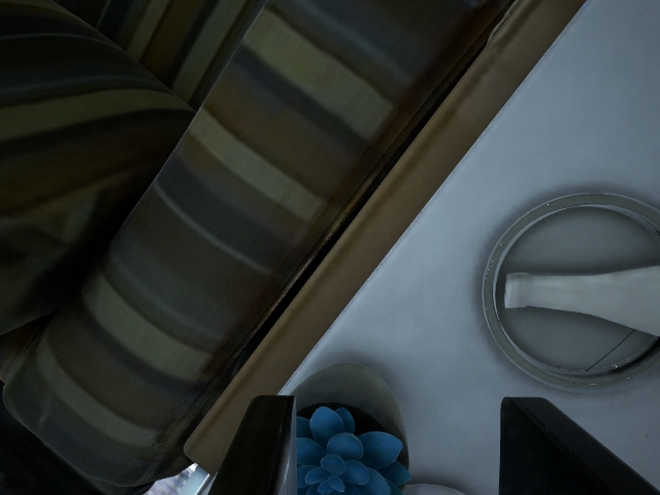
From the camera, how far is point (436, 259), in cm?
21.0 cm from the camera.
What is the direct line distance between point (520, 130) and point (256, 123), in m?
~0.150 m
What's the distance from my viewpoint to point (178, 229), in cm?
Looks like 28.0 cm.
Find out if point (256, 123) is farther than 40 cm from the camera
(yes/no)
No
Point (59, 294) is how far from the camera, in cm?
29.9 cm.
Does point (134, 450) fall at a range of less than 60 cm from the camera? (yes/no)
Yes
